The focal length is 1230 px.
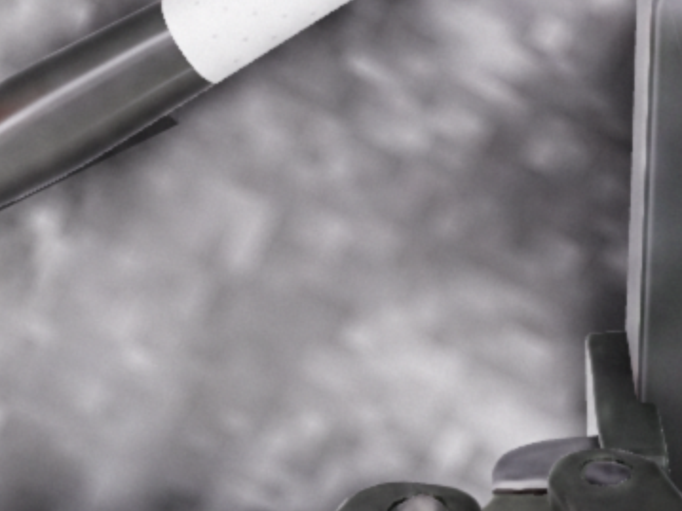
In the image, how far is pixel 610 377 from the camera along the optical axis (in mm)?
146

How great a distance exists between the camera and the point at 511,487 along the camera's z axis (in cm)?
12.9

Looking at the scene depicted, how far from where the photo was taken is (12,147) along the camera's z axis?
0.547 ft

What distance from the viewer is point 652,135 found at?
0.127 m

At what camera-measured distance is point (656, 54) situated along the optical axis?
124 millimetres

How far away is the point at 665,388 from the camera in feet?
0.447

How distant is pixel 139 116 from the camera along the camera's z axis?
6.53 inches
